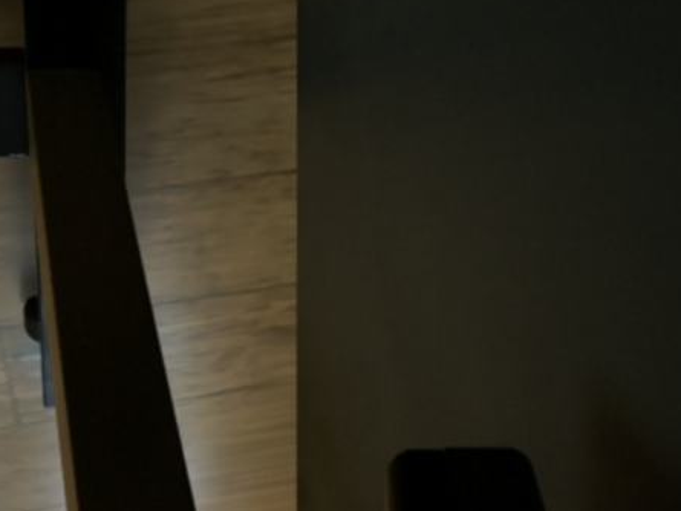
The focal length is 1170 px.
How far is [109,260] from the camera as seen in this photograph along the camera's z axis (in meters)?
0.66

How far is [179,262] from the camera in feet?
3.65

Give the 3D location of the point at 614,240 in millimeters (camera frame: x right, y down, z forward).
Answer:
(20, -1, 87)

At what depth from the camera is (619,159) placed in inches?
3.34

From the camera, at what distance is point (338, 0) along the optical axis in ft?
0.55

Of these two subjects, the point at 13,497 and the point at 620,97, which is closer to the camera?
the point at 620,97

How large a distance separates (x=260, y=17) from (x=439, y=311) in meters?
0.86

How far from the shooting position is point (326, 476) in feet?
0.76

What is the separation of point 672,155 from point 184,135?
3.169 feet

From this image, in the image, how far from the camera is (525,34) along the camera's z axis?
99 millimetres

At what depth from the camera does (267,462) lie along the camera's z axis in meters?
1.32

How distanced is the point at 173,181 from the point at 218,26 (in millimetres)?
157

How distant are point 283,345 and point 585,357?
112.3 centimetres

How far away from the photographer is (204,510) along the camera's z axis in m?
1.35

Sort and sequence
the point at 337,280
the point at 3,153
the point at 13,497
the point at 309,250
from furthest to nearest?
the point at 13,497, the point at 3,153, the point at 309,250, the point at 337,280

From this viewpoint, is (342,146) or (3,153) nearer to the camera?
(342,146)

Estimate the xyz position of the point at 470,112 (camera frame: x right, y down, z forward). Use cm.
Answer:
(1.3, -1.4, 11.6)

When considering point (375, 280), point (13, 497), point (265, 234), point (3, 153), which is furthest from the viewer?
point (13, 497)

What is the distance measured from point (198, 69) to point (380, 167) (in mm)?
854

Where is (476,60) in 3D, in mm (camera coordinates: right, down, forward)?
(13, -19, 112)

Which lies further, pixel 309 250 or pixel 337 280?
pixel 309 250

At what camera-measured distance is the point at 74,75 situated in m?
0.82

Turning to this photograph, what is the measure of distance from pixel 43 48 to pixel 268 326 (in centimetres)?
45.6
